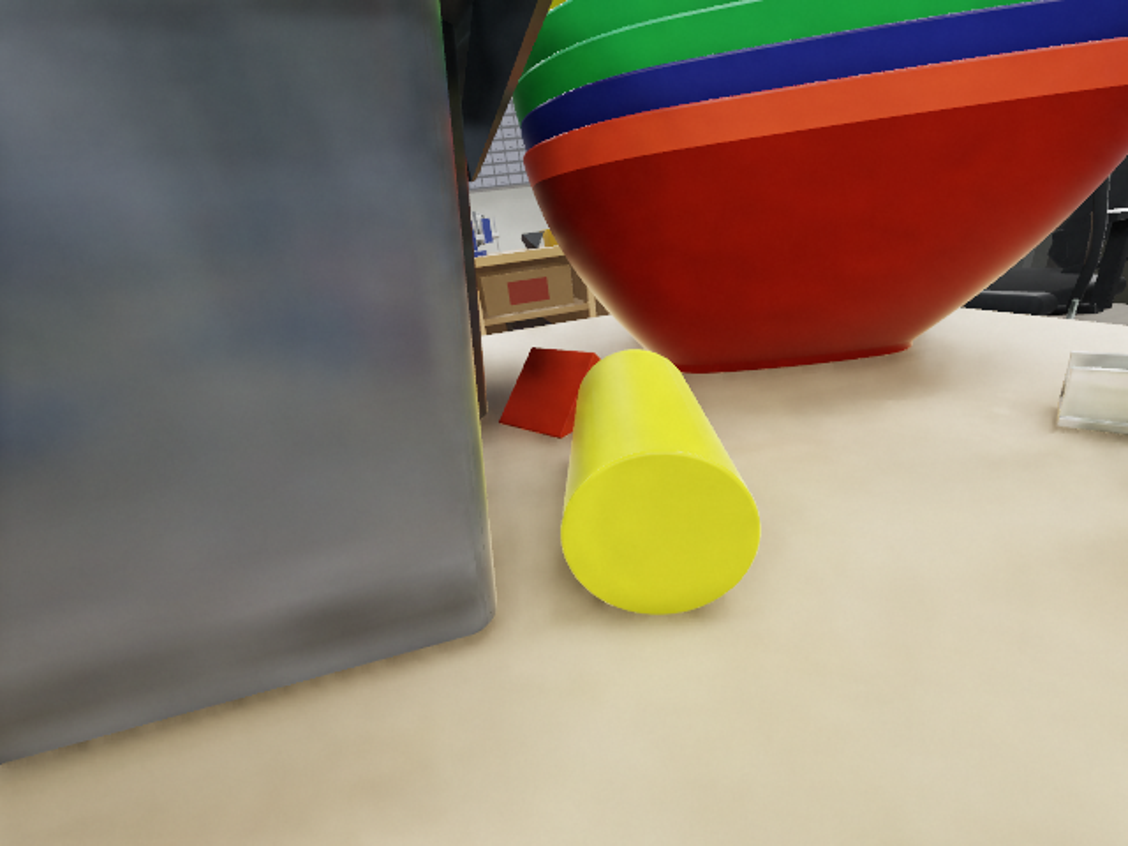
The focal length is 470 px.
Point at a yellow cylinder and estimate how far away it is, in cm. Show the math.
Position in the image: (647, 485)
Opposite edges: (560, 536), (720, 443)
Size in pixels = √((720 - 560)² + (536 - 443)²) = 185 px
Real size ≈ 2.8 cm
Distance = focal length × real size / size in pixels = 470 × 2.8 / 185 = 7.1 cm
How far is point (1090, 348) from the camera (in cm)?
16.2
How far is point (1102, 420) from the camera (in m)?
0.110
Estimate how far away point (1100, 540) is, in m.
0.079
